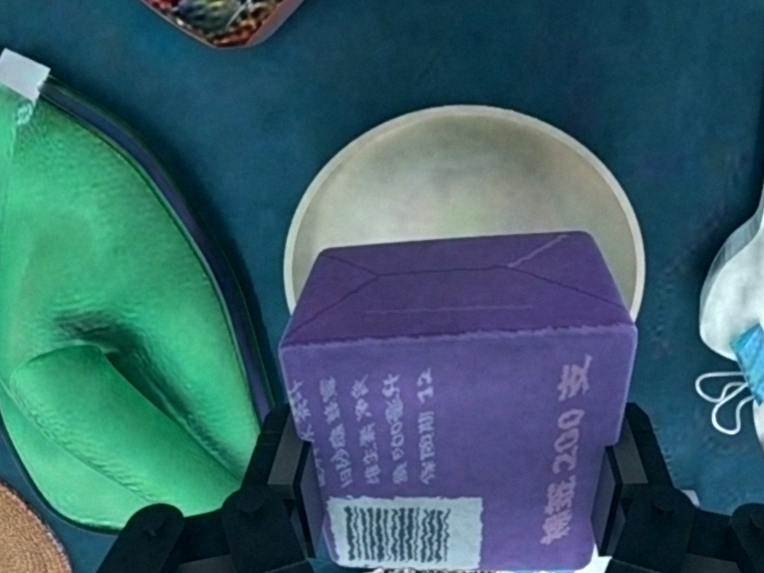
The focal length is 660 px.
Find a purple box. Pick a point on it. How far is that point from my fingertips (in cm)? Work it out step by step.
Where the fingertips would meet: pixel (456, 416), depth ≈ 15.7 cm
Purple box: pixel (536, 351), depth ≈ 11.9 cm
Forward = object depth − fingertip depth = 11.9 − 15.7 = -3.8 cm
Right of the fingertips ≈ 1.4 cm
Down from the fingertips ≈ -1.5 cm
Straight-line distance = √(forward² + right² + down²) = √((-3.8)² + 1.4² + (-1.5)²) = 4.3 cm
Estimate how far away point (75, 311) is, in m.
0.238
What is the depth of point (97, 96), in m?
0.230
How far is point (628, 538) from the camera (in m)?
0.109
